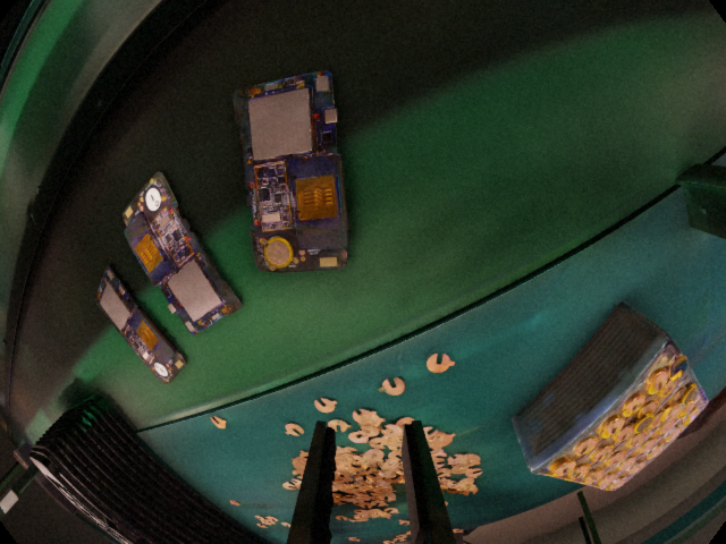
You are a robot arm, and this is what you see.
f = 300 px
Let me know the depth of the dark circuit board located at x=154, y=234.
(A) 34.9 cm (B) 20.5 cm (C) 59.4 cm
(B) 20.5 cm
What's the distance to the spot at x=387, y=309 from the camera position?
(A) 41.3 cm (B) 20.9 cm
(B) 20.9 cm
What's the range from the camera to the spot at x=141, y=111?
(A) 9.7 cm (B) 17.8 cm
(B) 17.8 cm
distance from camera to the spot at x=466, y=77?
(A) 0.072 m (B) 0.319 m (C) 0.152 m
(C) 0.152 m
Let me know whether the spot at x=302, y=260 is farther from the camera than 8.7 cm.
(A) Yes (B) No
(A) Yes
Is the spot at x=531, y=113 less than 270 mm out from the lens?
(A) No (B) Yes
(B) Yes
